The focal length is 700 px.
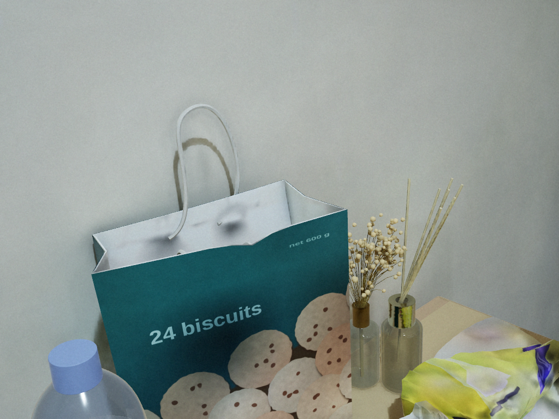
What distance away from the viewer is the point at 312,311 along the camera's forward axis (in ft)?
2.103

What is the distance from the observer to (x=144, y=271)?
1.838ft

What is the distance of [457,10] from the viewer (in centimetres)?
91.9

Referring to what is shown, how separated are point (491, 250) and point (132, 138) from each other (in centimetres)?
71.8

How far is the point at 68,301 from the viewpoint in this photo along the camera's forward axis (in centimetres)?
61.8

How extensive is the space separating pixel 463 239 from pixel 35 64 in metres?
0.724

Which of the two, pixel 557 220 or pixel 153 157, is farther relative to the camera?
pixel 557 220

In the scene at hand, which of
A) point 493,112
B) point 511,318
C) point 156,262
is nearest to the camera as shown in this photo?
point 156,262

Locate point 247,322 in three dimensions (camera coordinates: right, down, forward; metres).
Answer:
(-0.028, 0.098, 0.609)

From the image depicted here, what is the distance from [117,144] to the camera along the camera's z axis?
0.614 metres

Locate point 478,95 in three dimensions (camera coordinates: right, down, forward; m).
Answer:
(0.284, -0.163, 1.004)

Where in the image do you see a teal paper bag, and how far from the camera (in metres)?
(269, 268), 0.603 metres

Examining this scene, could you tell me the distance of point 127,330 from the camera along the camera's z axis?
0.569m

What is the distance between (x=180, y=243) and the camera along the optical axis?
65.1 cm

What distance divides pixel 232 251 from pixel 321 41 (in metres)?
0.292

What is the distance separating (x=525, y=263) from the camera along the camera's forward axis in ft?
4.099

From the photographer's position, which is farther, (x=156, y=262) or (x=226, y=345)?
(x=226, y=345)

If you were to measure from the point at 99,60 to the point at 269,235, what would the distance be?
203 mm

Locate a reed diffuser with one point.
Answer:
[410,332]
